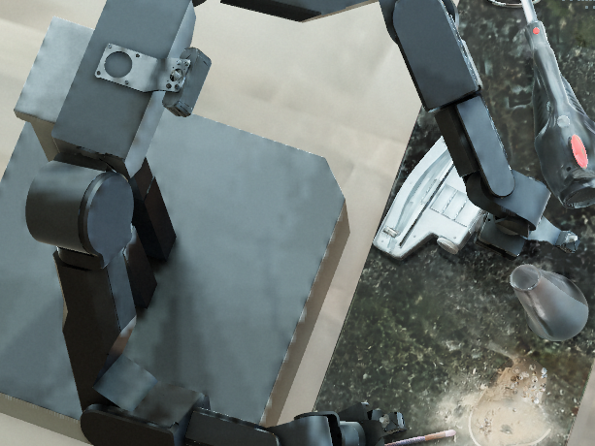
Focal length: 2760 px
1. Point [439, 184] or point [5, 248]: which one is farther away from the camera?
point [5, 248]
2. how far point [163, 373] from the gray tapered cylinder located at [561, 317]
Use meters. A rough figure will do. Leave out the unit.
1.1
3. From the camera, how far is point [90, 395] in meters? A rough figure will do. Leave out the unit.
4.0
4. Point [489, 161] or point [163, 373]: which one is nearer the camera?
point [489, 161]
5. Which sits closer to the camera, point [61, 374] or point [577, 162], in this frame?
point [577, 162]
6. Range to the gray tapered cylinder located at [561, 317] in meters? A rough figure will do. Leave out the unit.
4.0
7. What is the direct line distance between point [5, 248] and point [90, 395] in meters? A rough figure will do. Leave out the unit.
1.0
